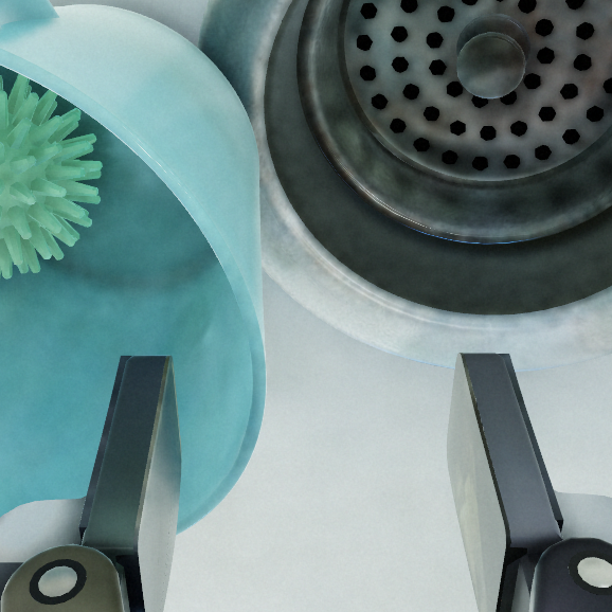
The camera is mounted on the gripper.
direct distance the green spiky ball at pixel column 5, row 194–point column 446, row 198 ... 11 cm
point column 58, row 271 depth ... 21 cm
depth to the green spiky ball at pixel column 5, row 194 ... 17 cm
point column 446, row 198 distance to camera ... 24 cm
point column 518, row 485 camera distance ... 12 cm
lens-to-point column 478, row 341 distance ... 21 cm
